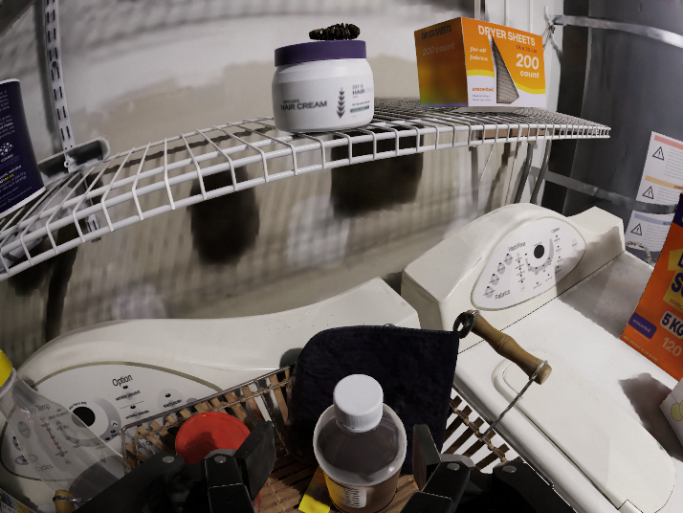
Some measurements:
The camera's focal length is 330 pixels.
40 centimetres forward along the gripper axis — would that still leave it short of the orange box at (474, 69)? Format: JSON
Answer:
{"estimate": false}
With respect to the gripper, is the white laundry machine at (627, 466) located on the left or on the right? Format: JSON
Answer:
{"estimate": "right"}
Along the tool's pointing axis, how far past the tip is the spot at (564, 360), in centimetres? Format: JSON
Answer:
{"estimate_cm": 28.9}
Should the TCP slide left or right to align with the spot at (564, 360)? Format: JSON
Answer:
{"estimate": "right"}
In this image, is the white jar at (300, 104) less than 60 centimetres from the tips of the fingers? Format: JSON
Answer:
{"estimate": true}
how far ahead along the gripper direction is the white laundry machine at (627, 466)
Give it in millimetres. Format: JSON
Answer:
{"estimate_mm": 125}
